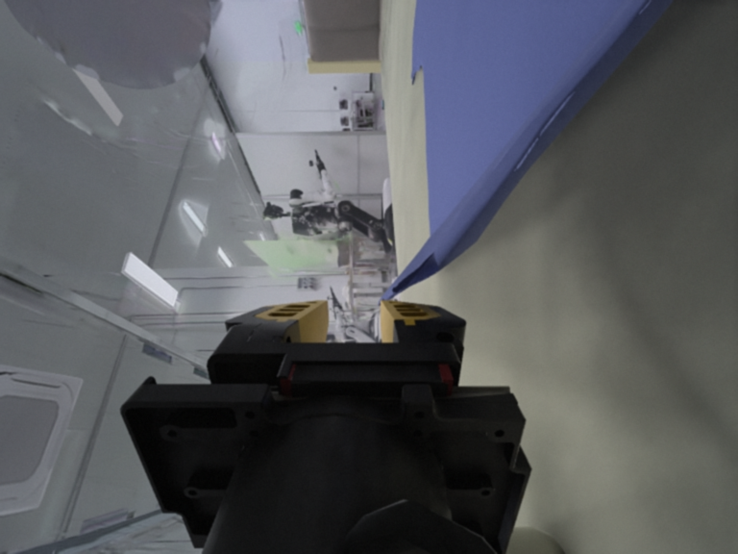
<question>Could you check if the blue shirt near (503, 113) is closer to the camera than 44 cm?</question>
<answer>Yes</answer>
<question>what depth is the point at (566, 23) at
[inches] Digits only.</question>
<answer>6.9</answer>
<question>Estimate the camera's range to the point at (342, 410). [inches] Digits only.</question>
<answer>3.0</answer>
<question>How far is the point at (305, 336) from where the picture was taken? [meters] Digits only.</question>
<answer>0.125</answer>
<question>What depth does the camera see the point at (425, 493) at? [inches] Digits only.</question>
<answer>2.7</answer>
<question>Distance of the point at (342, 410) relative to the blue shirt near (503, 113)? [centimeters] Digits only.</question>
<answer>26.4</answer>
